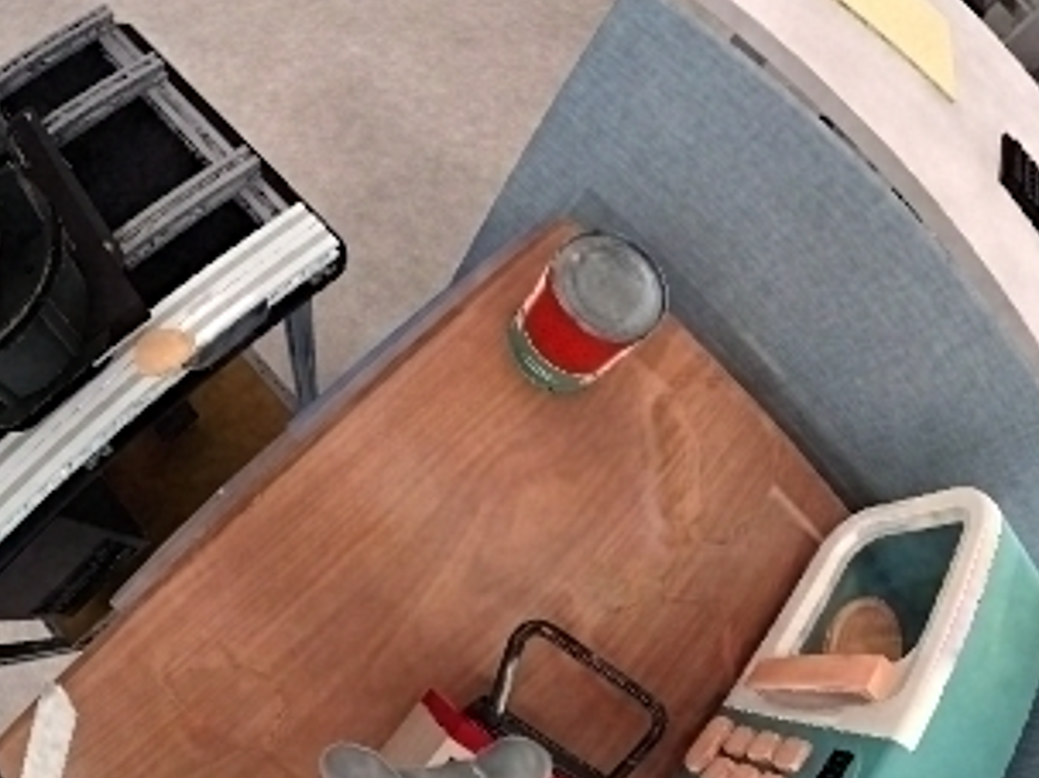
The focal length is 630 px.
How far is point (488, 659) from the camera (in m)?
0.31
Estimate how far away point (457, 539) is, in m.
0.33
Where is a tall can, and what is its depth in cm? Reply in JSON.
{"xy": [564, 341], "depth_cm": 31.0}
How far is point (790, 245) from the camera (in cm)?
35.7
